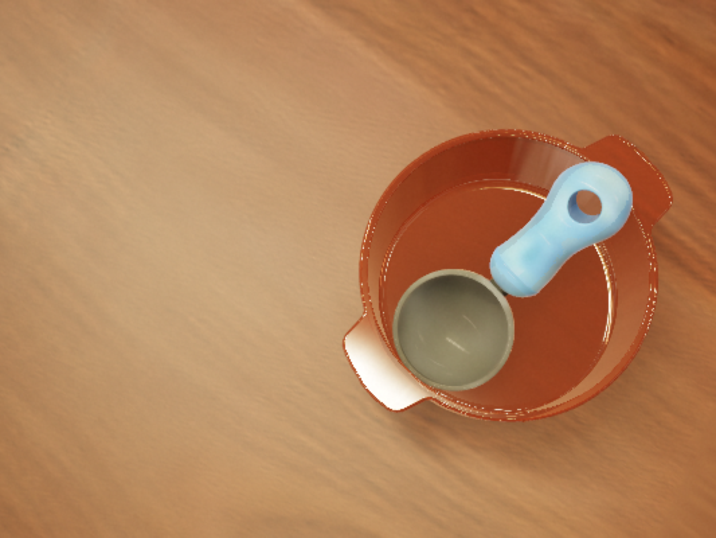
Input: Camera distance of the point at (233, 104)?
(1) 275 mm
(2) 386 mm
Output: 2
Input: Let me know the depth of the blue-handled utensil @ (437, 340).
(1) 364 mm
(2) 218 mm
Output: 1
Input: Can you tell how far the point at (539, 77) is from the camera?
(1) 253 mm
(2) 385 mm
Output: 2
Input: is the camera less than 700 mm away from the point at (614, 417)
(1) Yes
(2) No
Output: 1
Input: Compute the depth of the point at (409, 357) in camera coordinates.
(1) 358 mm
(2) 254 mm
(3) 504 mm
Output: 1
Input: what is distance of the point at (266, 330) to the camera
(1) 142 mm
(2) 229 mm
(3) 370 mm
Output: 3
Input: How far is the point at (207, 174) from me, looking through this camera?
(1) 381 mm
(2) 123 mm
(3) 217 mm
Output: 1
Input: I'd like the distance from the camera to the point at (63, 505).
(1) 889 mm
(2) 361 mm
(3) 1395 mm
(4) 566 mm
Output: 2
